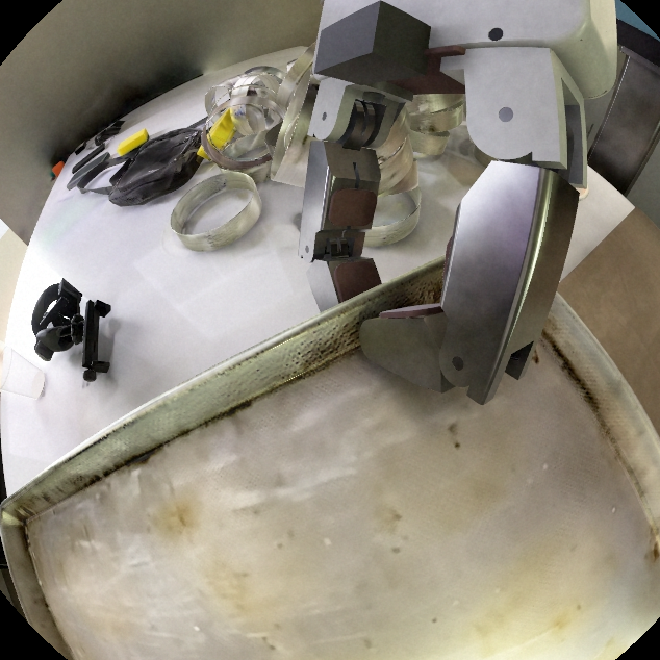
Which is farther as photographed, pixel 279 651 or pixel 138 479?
pixel 138 479

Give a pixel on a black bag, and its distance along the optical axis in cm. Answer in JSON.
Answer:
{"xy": [153, 179], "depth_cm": 39.5}

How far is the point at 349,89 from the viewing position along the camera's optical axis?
11.3 cm

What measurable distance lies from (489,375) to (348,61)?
0.382 ft

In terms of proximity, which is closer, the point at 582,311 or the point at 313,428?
the point at 313,428

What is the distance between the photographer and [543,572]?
8.7 cm

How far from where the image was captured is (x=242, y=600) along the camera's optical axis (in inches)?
4.02

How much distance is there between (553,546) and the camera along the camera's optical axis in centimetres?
9.2

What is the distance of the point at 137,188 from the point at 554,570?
65.5cm

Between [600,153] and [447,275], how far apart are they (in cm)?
72.0

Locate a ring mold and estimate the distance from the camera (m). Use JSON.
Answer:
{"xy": [221, 182], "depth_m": 0.382}

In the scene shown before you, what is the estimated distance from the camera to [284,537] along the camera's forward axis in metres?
0.12

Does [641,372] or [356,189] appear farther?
[641,372]

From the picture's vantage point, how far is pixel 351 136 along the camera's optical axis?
0.449 ft

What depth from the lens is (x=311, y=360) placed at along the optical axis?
153 millimetres

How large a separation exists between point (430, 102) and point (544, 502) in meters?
0.41

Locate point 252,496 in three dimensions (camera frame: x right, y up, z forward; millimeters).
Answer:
(-39, -83, 129)

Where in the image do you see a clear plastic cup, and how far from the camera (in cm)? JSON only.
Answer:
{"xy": [24, 378], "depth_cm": 25.1}

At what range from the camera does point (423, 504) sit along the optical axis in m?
0.12

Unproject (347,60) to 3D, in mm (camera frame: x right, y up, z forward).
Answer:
(5, 92, 72)
